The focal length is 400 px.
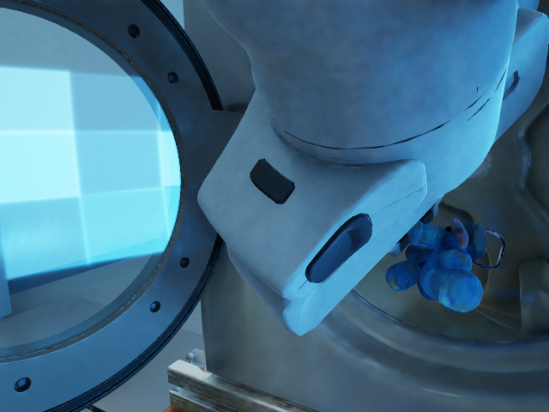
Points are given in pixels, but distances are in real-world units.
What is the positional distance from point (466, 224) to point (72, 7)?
26.0 centimetres

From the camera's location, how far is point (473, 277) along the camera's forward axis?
0.229m

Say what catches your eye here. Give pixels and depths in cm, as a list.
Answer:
- blue plush toy (430,253): 27.5 cm

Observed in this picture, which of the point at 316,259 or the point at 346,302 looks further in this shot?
the point at 346,302

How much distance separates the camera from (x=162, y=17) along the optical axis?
233 millimetres

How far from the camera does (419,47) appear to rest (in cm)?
9.6

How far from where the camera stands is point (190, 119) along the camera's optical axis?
249 mm

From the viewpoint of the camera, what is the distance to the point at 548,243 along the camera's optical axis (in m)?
0.296

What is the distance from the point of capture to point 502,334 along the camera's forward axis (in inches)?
10.45

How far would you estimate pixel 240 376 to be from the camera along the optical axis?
0.325 meters

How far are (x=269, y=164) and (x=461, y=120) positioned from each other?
68mm

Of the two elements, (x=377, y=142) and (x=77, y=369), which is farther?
(x=77, y=369)

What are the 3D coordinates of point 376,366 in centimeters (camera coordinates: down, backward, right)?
(10.6, -26.4, 6.7)

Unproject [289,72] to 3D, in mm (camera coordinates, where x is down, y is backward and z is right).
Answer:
(-36, -109, 4)

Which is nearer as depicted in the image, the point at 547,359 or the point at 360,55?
the point at 360,55

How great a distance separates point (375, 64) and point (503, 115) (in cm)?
15.5

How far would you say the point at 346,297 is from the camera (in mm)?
297

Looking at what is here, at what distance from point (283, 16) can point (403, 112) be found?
45 mm
